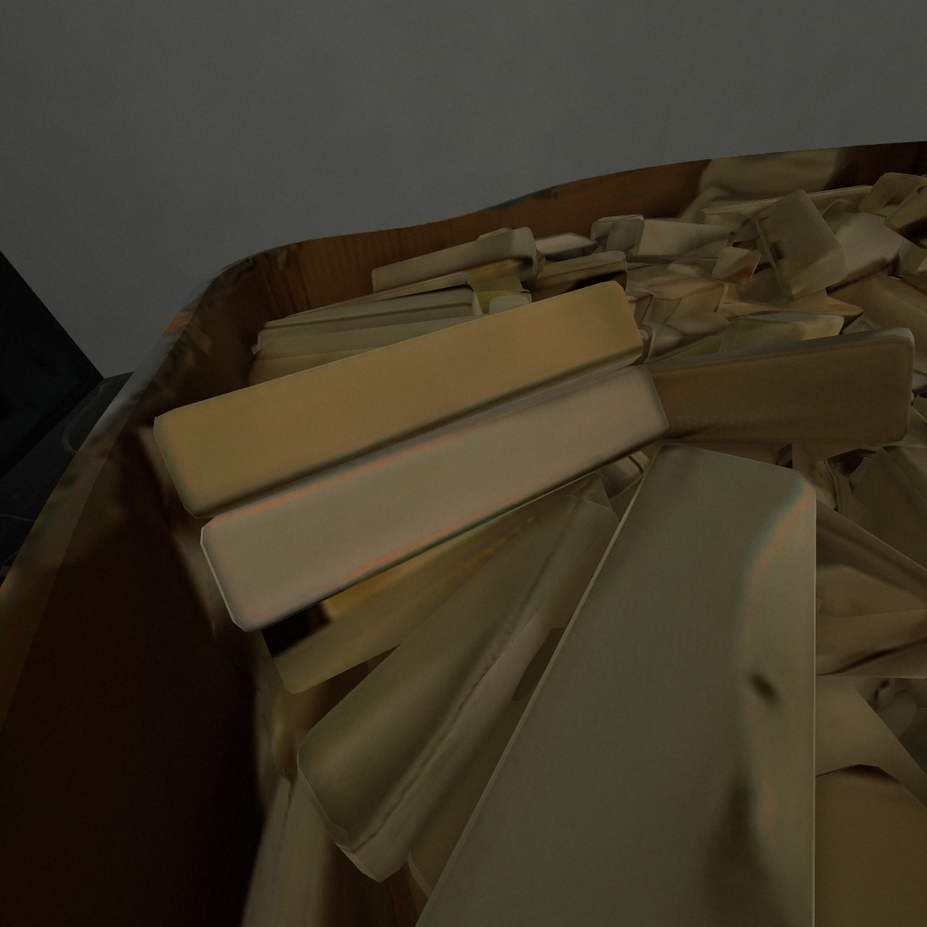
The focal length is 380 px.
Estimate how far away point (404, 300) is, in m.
0.165
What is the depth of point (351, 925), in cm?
7.7
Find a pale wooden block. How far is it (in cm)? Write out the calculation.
Position in the image: (431, 501)
Opposite edges: (216, 582), (659, 398)
Span in the image = sqrt((659 - 216)**2 + (582 - 398)**2) = 480 px
Actual span ~ 10.6 cm
Distance from the camera = focal length * actual span / span in the image = 380 * 10.6 / 480 = 8.4 cm
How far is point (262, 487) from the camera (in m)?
0.072
